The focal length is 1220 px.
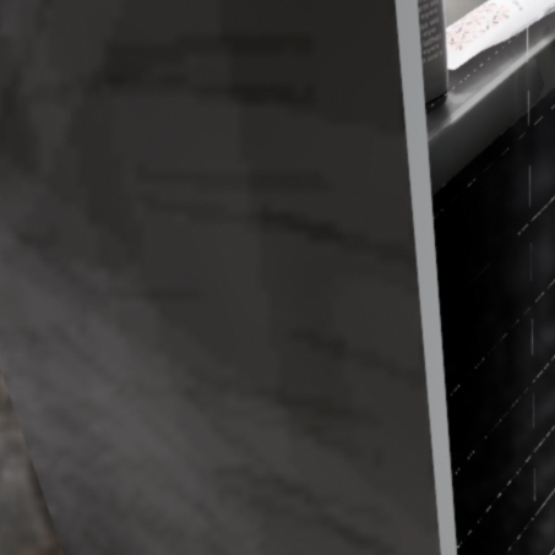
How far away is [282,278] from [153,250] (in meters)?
0.122

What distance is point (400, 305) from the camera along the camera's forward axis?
2.296 ft

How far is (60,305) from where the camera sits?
984 millimetres

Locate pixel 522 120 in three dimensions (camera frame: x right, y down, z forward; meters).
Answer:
(0.162, -0.103, 0.797)

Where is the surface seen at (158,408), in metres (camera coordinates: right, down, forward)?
(-0.094, 0.103, 0.970)

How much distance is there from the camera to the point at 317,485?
0.873 metres

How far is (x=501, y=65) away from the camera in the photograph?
2.487ft

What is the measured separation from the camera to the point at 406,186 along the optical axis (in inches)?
25.23

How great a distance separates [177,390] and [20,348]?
21.4 cm

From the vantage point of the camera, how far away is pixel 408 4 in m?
0.583

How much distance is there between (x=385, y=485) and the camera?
816 millimetres

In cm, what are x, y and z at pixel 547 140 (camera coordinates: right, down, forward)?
(18.6, -9.5, 83.4)

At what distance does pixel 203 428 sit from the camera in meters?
0.938

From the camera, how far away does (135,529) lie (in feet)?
3.722
